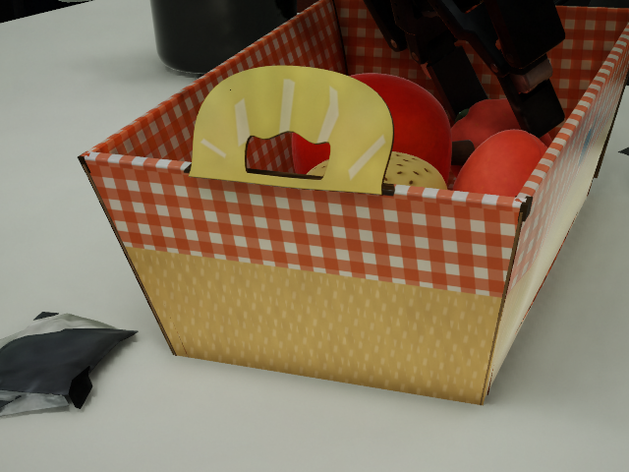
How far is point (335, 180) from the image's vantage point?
1.381 ft

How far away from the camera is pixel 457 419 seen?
17.89 inches

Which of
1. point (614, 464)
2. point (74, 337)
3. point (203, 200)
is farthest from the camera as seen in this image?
point (74, 337)

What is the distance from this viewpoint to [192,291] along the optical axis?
48.4cm

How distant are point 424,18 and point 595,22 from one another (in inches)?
3.79

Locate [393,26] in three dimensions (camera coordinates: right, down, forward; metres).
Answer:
(0.042, -0.111, 0.626)

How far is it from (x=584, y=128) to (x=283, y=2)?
0.428m

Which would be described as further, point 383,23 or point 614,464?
point 383,23

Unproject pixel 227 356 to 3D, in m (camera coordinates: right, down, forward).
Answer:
(-0.037, 0.051, 0.500)

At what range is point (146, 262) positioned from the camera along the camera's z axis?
0.483m

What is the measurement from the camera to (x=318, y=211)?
0.432 m

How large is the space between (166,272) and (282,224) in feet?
0.215

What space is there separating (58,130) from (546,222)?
1.419 ft

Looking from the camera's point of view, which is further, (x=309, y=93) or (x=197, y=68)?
(x=197, y=68)

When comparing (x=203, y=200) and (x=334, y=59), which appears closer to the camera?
(x=203, y=200)

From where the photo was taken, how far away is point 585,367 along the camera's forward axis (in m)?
0.482

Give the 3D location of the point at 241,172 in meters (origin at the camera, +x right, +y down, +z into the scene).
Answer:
(-0.027, -0.023, 0.434)

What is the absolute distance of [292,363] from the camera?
0.488 meters

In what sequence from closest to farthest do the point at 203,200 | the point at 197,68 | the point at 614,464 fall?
the point at 614,464 → the point at 203,200 → the point at 197,68

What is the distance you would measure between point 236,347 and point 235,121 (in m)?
0.106

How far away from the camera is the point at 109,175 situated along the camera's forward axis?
0.462 m

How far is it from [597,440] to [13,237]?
1.118 feet

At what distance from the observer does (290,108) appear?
431 mm
